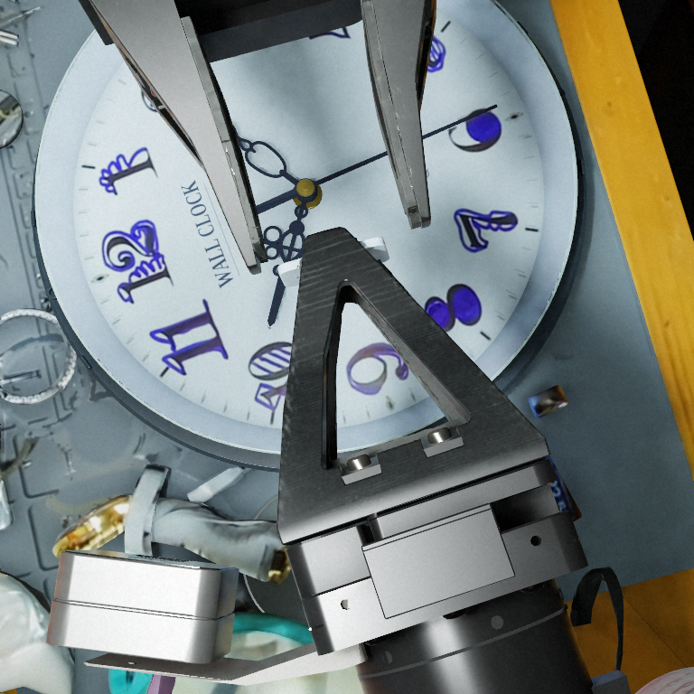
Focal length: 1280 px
the wrapped gold watch seen at [181, 526] camera range	533 mm
the wrapped gold watch seen at [181, 526] distance from the silver ring seen at [60, 383]	87 mm
3D dist point [72, 398] to point [557, 600]	305 mm
which farther point [199, 78] vs the silver ring seen at [60, 383]	the silver ring seen at [60, 383]
depth reading for point [1, 341]	575 mm
depth of point [148, 14]	325 mm
distance from camera to point [72, 398]	570 mm
measured distance point [1, 341] to point [261, 574]	159 mm
